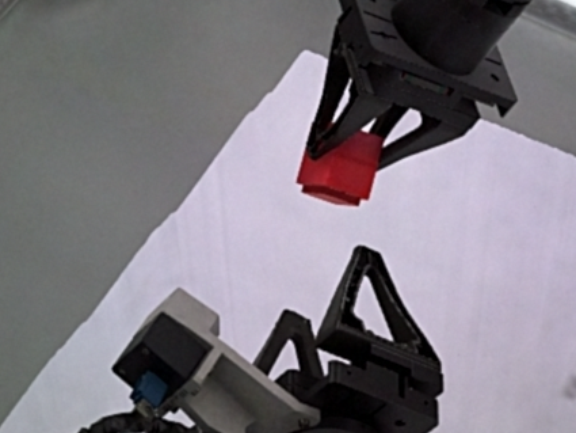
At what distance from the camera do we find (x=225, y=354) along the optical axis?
3.979ft

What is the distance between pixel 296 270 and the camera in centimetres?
159.1

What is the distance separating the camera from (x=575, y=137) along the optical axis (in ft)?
8.098

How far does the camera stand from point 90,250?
7.819 feet

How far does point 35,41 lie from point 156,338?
1401 millimetres

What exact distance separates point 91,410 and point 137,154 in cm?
95.9

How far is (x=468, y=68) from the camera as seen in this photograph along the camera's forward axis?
1.391 metres

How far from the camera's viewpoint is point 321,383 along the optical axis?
3.960 ft

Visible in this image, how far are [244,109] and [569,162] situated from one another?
2.903ft

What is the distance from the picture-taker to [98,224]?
2.404 metres

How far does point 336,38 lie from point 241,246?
218mm

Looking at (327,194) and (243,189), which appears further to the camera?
(243,189)

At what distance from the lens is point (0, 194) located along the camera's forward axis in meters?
2.432

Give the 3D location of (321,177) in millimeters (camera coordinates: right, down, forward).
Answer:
(19, -22, 1434)

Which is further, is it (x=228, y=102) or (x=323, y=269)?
(x=228, y=102)

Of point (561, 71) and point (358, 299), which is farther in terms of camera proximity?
point (561, 71)

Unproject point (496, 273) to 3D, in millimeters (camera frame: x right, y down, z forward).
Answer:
(129, 35, 1586)

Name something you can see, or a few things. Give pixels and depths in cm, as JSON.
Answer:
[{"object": "red toy building block", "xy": [327, 181], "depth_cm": 143.1}]
